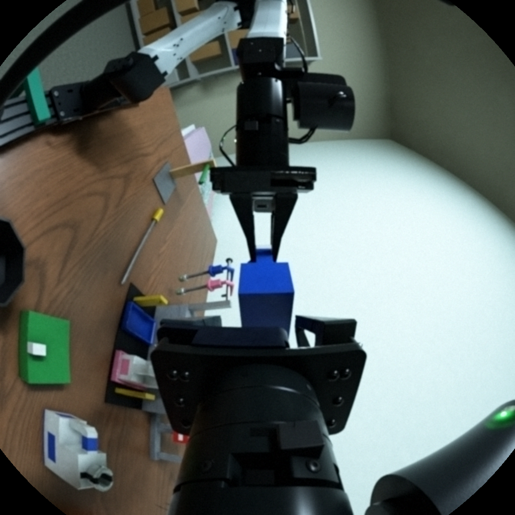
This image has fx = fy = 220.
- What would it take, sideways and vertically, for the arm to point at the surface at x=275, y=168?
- 1.6 cm to the right, then 13.9 cm up
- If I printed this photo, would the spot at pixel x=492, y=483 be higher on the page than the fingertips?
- no
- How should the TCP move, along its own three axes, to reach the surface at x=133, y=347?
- 25.0 cm to the left, then 14.6 cm down, then 15.9 cm forward
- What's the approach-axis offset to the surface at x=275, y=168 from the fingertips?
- 2.0 cm
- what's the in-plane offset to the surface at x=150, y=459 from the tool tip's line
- 22.7 cm to the left, then 37.7 cm down
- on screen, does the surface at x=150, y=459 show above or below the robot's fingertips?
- below
